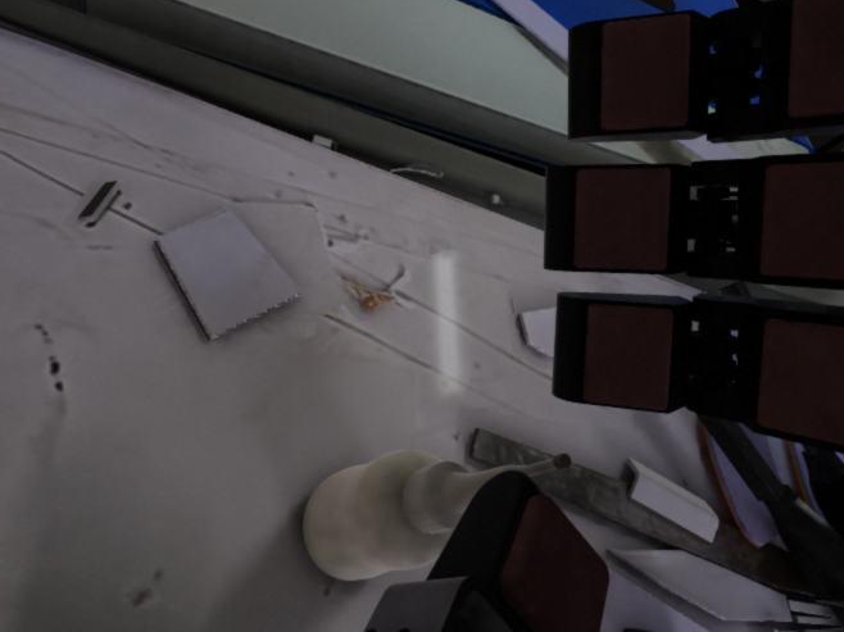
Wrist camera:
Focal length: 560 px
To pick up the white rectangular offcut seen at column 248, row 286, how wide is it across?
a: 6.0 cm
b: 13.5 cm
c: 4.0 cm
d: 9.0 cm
c
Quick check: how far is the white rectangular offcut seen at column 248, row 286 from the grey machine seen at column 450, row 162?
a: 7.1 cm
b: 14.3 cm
b
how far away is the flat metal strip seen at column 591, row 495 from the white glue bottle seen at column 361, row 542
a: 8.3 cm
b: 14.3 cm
b
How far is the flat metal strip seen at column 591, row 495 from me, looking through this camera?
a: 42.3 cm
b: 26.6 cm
b
